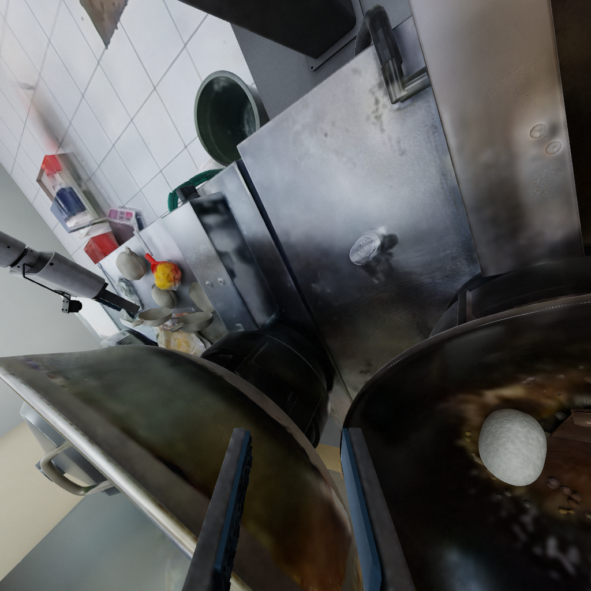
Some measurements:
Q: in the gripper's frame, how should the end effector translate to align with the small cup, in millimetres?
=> right: 96; up: 66
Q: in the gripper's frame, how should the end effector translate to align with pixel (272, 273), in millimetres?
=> left: 45; up: 9
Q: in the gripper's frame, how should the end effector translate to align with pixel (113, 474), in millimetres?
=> left: 103; down: 30
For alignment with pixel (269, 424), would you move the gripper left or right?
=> left
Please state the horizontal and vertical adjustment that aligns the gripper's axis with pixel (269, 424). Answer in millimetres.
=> left: 27; down: 94
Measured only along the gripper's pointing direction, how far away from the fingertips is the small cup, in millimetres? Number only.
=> 269
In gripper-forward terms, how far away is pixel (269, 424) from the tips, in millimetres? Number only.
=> 113
